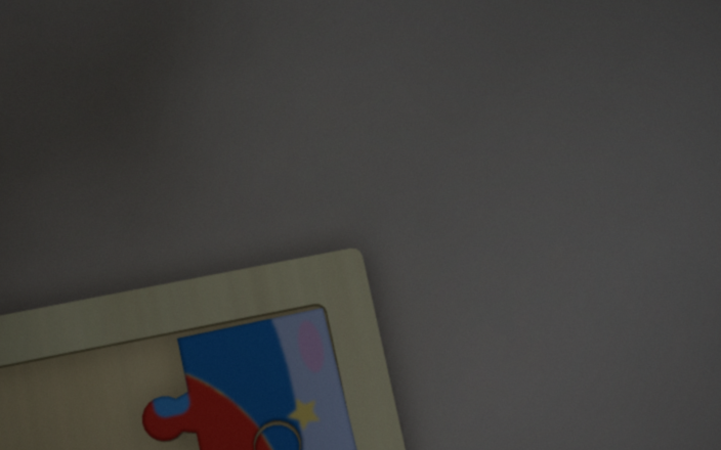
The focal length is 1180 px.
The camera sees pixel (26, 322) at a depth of 0.220 metres.
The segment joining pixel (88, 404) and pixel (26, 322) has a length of 0.019 metres.
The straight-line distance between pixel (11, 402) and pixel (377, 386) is 0.068 metres.
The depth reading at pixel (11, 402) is 0.219 metres.
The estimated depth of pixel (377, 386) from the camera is 0.223 metres.
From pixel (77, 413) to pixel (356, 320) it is 0.055 metres.
